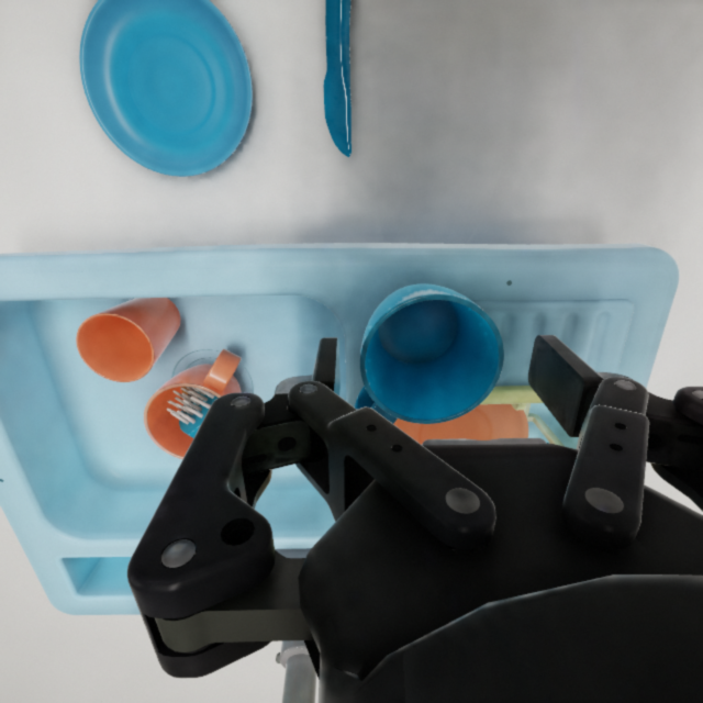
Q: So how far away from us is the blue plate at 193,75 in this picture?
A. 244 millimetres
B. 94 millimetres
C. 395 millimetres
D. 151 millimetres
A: A. 244 millimetres
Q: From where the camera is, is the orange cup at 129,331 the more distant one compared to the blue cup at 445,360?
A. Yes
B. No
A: A. Yes
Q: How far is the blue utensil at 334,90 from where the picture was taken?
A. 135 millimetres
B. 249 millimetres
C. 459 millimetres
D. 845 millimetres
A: B. 249 millimetres
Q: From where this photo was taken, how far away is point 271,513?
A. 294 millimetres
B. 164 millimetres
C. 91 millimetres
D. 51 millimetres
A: A. 294 millimetres
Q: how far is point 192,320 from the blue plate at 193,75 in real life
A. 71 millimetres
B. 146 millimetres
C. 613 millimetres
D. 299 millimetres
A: B. 146 millimetres
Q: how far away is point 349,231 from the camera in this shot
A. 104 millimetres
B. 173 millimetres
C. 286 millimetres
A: C. 286 millimetres
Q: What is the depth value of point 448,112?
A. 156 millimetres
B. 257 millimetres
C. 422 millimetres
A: B. 257 millimetres
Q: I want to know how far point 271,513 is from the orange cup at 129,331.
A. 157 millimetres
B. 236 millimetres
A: A. 157 millimetres
